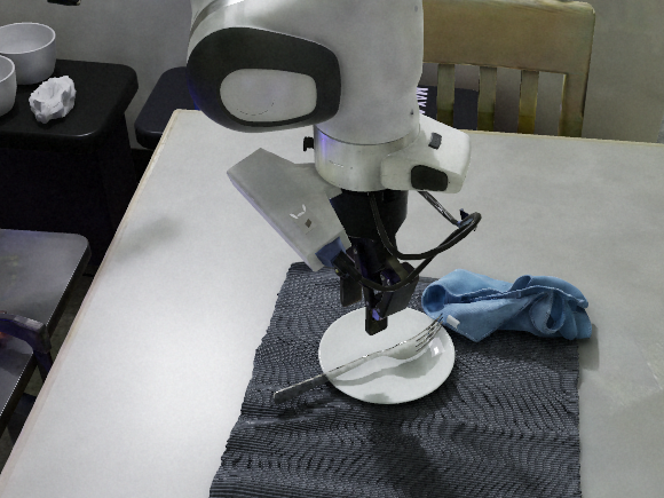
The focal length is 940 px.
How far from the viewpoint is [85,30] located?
2262 mm

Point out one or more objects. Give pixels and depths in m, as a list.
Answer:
- blue cloth [543,305]: 0.968 m
- white plate [388,389]: 0.930 m
- crumpled tissue [58,95]: 1.971 m
- fork [281,397]: 0.912 m

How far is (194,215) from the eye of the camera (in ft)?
3.837

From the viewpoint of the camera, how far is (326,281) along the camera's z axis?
1.067 metres

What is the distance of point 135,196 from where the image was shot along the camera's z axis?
3.941ft

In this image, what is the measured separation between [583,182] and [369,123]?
1.901 feet

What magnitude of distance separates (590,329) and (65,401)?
0.538 metres

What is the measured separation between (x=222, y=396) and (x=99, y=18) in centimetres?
151.9

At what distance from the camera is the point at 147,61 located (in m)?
2.289

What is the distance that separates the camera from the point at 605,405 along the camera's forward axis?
922mm

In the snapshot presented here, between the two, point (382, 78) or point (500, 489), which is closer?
point (382, 78)

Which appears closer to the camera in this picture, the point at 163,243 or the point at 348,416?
the point at 348,416

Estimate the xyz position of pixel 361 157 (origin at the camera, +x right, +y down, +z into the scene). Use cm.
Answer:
(2.3, -7.2, 74.2)

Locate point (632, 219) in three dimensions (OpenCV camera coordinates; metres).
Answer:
(0.378, -0.038, 1.158)

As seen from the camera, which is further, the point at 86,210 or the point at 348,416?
the point at 86,210

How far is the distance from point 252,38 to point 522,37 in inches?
29.91

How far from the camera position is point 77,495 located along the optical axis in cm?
85.6

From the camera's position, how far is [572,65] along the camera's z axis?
134.4cm
